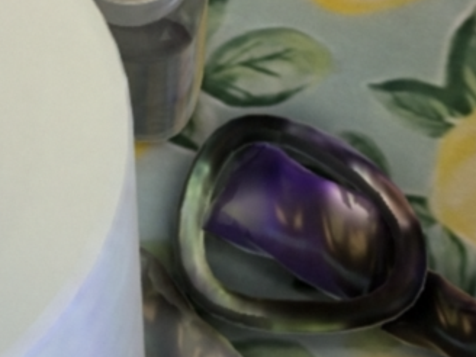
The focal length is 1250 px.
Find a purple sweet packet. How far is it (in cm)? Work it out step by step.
Position in the image: (302, 214)
Endpoints: (286, 267), (330, 181)
Size in pixels = sqrt((330 - 286)**2 + (267 - 181)**2) = 97 px
Physical size ~ 3.5 cm
Depth = focal length * physical size / size in pixels = 1250 * 3.5 / 97 = 45.1 cm
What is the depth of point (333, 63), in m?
0.507
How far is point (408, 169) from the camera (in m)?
0.484
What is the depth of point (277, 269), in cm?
46.6
